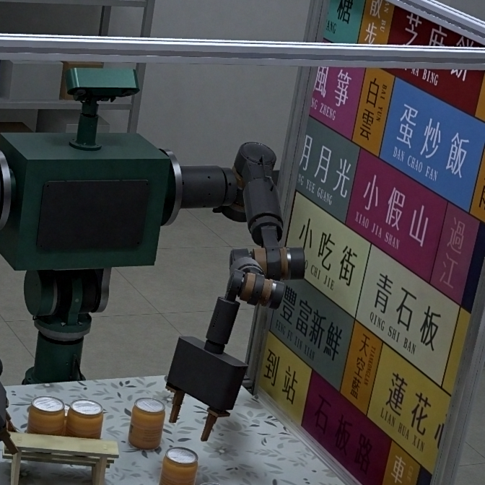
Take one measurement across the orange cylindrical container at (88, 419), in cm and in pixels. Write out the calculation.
Physical span ≈ 6.5 cm
Opposite edges: (67, 416), (103, 421)
Span in pixels = √((103 - 67)² + (421 - 416)²) = 36 px
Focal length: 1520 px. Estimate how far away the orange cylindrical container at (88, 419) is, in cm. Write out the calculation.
Distance = focal length × physical span / span in pixels = 1520 × 6.5 / 36 = 274.4 cm
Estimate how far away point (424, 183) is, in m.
2.855
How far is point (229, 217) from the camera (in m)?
3.356
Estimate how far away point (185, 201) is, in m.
3.247
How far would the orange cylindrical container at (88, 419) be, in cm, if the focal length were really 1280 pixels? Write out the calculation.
Distance = focal length × physical span / span in pixels = 1280 × 6.5 / 36 = 231.1 cm
